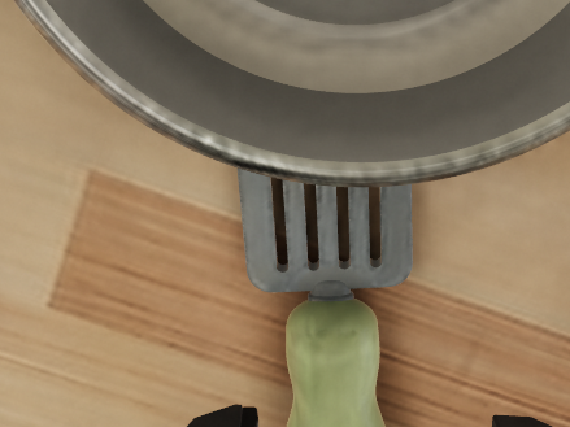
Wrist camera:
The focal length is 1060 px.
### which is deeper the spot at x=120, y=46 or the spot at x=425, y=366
the spot at x=425, y=366

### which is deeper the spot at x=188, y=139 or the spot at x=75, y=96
the spot at x=75, y=96

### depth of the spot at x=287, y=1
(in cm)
approximately 19.8cm

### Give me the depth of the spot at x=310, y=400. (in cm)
approximately 20.8cm

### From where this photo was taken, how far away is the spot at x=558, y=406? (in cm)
approximately 22.1cm

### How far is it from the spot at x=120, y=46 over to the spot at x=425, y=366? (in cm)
approximately 9.7cm

